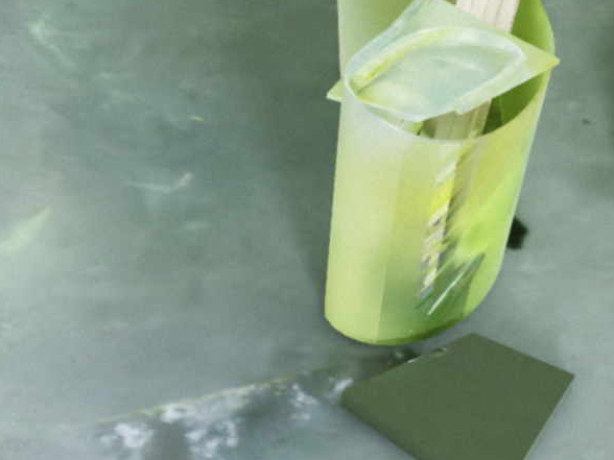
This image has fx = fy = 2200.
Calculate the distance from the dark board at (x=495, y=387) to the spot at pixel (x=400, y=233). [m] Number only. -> 0.20
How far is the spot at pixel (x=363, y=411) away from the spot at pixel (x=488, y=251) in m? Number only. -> 0.22
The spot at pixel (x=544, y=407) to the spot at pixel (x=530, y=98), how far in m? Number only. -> 0.33
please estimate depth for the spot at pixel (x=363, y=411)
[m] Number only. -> 2.29
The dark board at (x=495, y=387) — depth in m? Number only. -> 2.31
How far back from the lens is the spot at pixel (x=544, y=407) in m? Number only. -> 2.29
